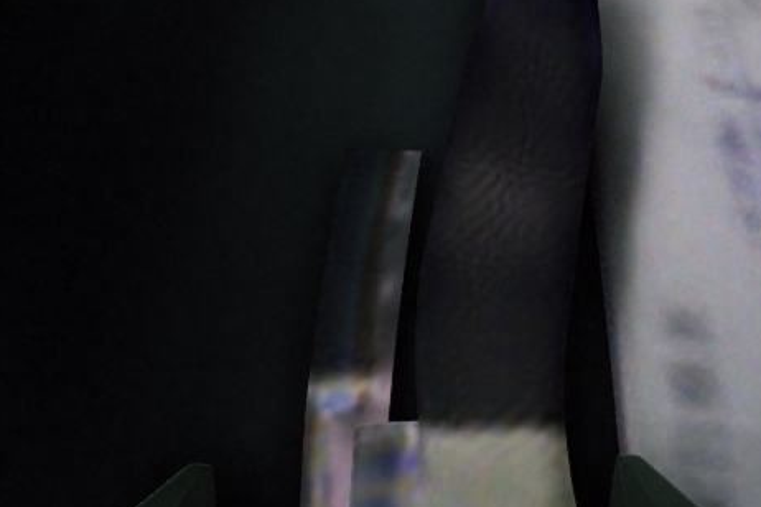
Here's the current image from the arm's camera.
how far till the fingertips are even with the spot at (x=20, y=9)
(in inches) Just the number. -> 2.4
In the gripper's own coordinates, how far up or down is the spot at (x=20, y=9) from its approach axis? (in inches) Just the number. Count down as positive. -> -2.1
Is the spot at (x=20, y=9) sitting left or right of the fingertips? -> left
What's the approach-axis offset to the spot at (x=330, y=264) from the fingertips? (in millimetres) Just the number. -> 27
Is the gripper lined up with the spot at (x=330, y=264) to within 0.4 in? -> No
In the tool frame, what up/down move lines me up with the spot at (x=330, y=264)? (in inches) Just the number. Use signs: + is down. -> -0.8
